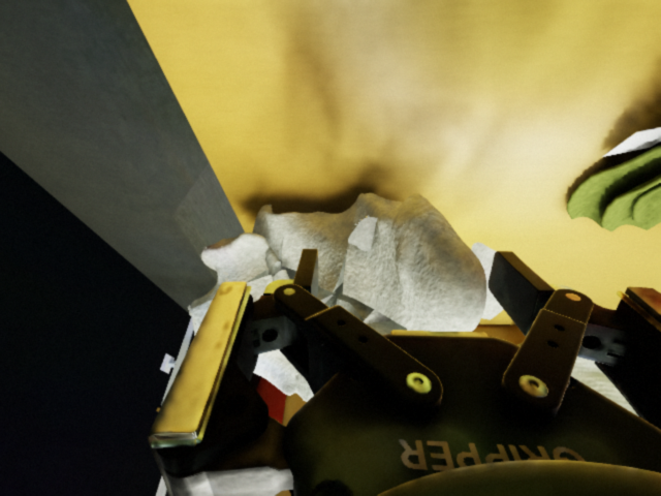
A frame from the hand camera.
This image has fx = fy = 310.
- How much further from the camera does the point at <93, 181> appear to be than the point at <73, 104>? Use centimeters.
- About 31.1 cm.
- Out of the point at <366, 48> and the point at <251, 264>, which is closer in?
- That's the point at <366, 48>.
- What is the depth value of the point at <85, 186>? Use centimeters.
- It's roughly 139.5 cm from the lens.
- Estimate how far from the lens the point at <516, 145> is. Use centimeters.
- Looks like 19.4 cm.
- Tell me the distance between the point at <85, 186> and the point at <93, 181>. Use centimeters.
- Close to 7.2 cm.
- Roughly how far is the point at <251, 264> from the point at <366, 48> in the actual scene? Use centimeters.
- approx 14.8 cm
